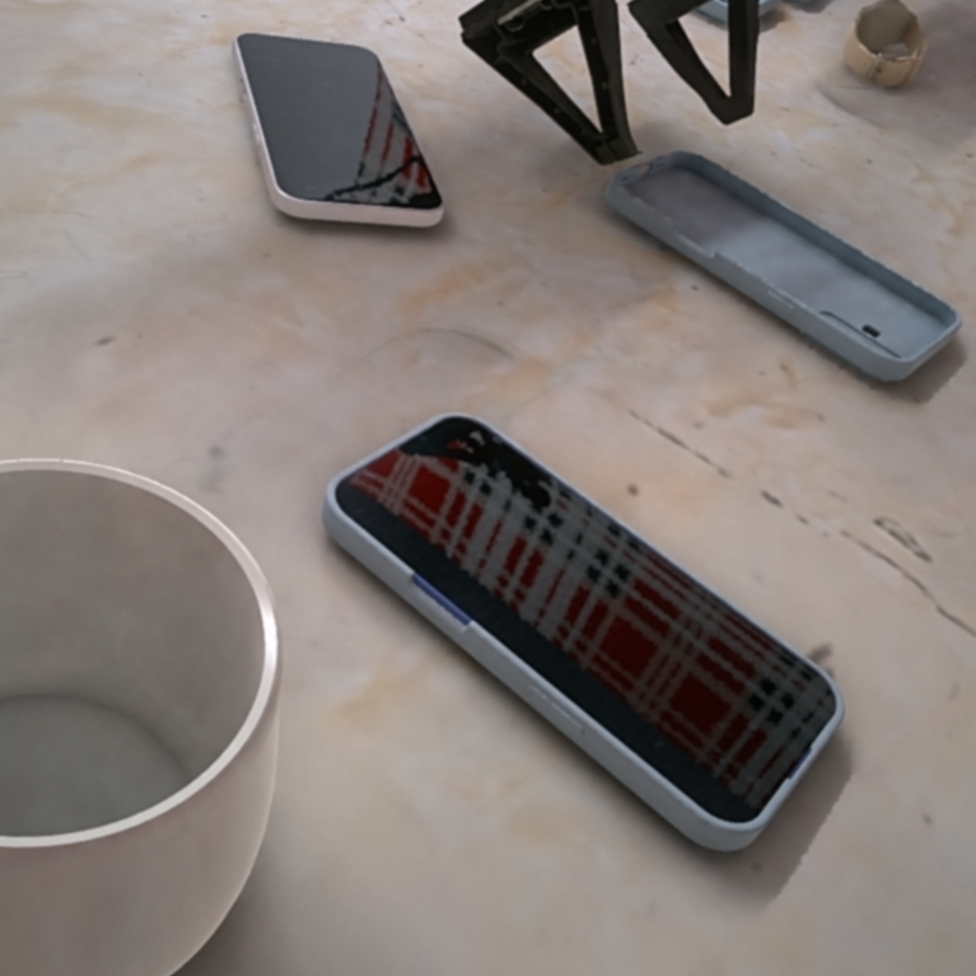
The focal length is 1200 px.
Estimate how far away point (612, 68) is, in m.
0.475
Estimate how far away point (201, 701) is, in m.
0.284
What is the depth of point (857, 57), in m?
0.704
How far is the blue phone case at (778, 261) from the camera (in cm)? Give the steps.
Physical size ≈ 15.5 cm
Endpoints: (625, 169), (932, 354)
Apparent size = √((932 - 625)² + (354 - 169)²) = 358 px
Depth = focal length · physical size / apparent size = 1200 · 15.5 / 358 = 52.0 cm
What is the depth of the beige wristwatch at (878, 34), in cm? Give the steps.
Physical size ≈ 4.6 cm
Endpoints: (855, 21), (922, 59)
Apparent size = √((922 - 855)² + (59 - 21)²) = 77 px
Depth = focal length · physical size / apparent size = 1200 · 4.6 / 77 = 71.7 cm
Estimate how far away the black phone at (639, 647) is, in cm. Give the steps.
Physical size ≈ 14.5 cm
Endpoints: (387, 453), (797, 770)
Apparent size = √((797 - 387)² + (770 - 453)²) = 518 px
Depth = focal length · physical size / apparent size = 1200 · 14.5 / 518 = 33.6 cm
